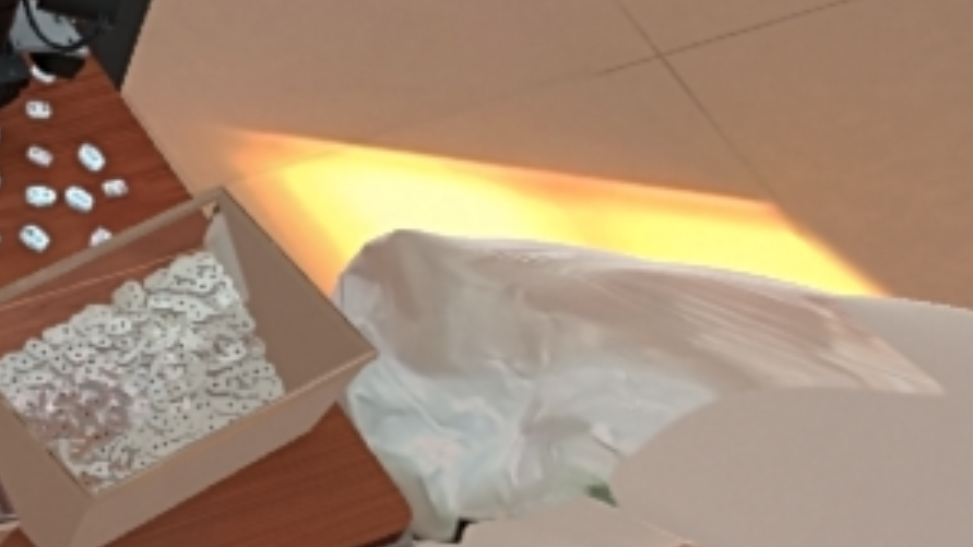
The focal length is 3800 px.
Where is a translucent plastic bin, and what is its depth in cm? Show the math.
Location: (47, 489)
Endpoints: (104, 240), (217, 481)
Apparent span = √((217 − 104)² + (481 − 240)²) = 266 px
Actual span ≈ 20.0 cm
Depth = focal length × actual span / apparent span = 3800 × 20.0 / 266 = 285.7 cm
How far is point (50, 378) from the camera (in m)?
2.86
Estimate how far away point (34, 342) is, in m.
2.86
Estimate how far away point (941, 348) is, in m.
3.52
